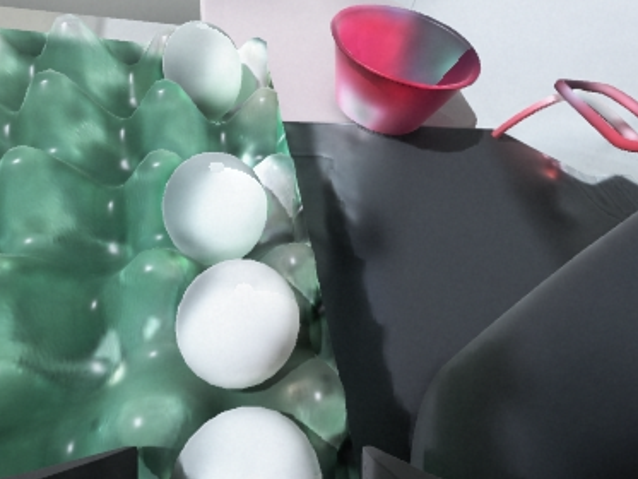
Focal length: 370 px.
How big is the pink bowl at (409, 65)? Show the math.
Actual size ~ 12.7 cm
Opposite edges: (335, 70), (480, 70)
Size in pixels = 480 - 335 = 145 px
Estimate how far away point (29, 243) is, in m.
0.149
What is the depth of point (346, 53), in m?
0.304
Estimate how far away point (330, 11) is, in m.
0.503
